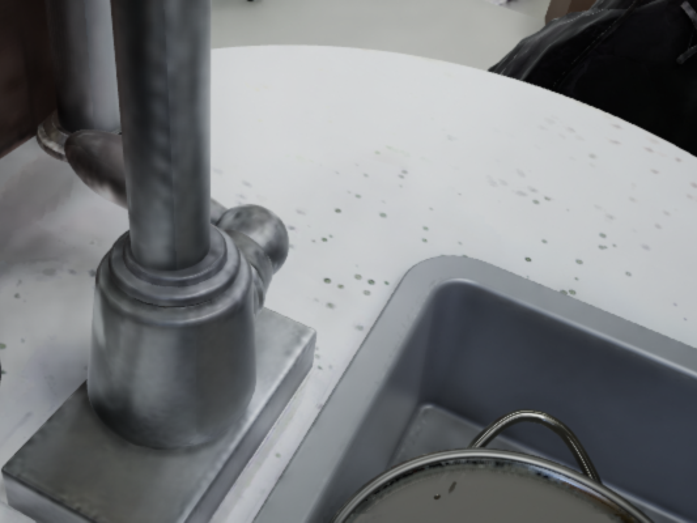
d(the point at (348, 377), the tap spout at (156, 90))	13.9cm
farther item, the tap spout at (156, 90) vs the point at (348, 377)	the point at (348, 377)
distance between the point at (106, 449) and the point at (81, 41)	16.6cm
